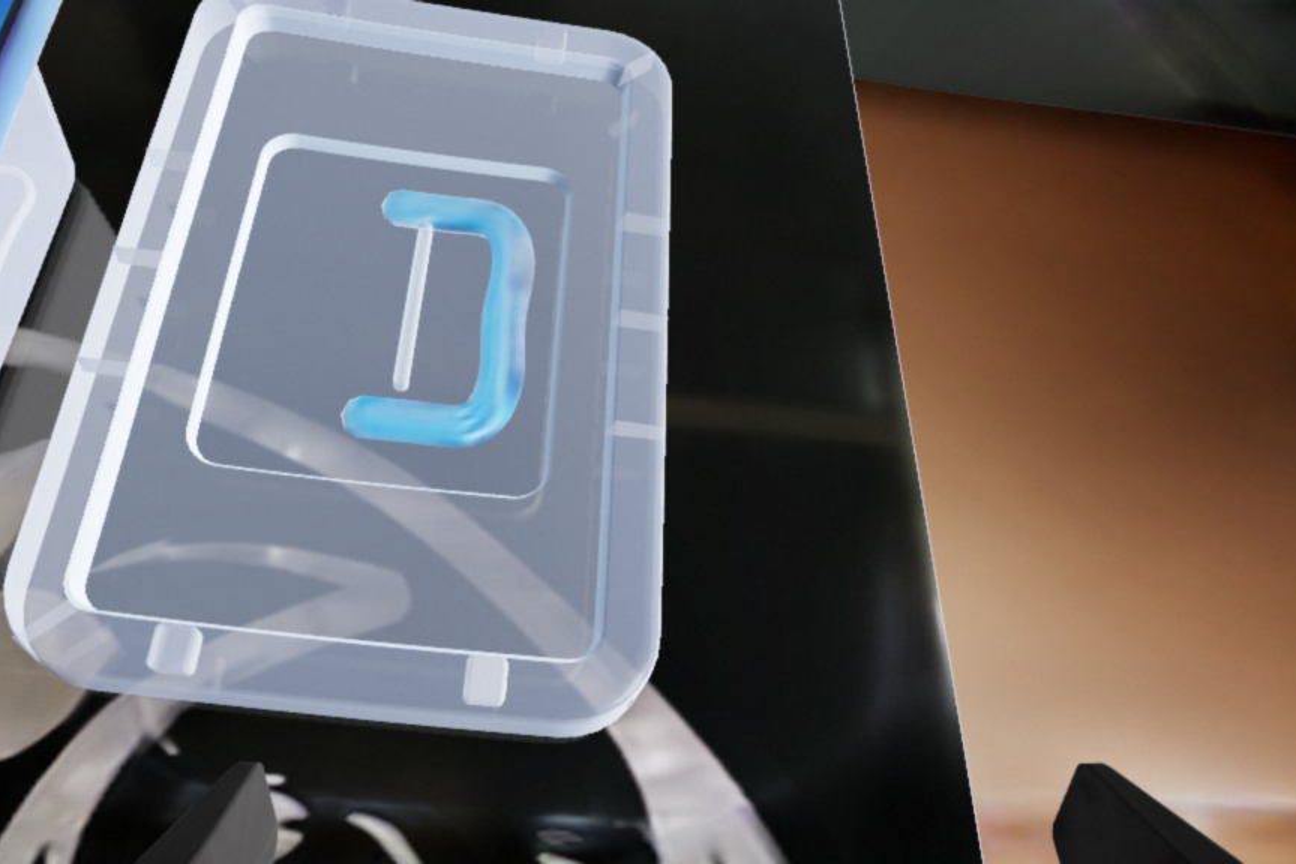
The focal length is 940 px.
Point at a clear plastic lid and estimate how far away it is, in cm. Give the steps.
Position in the image: (326, 521)
Edges: (87, 329), (665, 388)
Size in the image = √((665 − 87)² + (388 − 329)²) = 581 px
True size ≈ 18.8 cm
Distance from the camera = focal length × true size / size in the image = 940 × 18.8 / 581 = 30.4 cm
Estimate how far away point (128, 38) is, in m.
0.38
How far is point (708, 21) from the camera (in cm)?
43.4
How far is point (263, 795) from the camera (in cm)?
11.5
